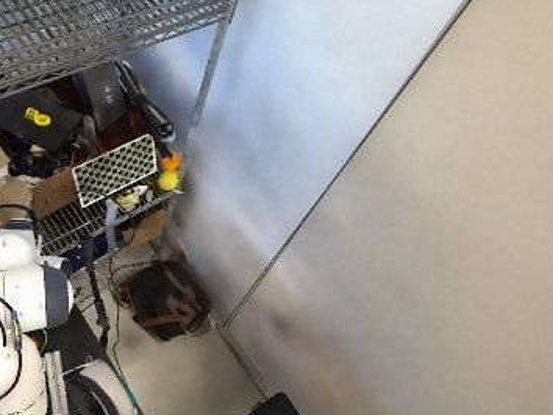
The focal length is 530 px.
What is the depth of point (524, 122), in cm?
93.6
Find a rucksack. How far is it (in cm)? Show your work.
Pixel: (177, 303)
Endpoints: (139, 326), (198, 281)
Size in pixels = sqrt((198 - 139)^2 + (326 - 281)^2) = 74 px
Actual size: about 32.6 cm
Depth = focal length * actual size / size in pixels = 530 * 32.6 / 74 = 233.5 cm
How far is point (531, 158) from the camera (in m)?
0.953
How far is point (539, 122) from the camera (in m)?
0.915
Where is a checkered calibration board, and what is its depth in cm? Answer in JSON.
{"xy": [107, 175], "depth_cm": 175.3}
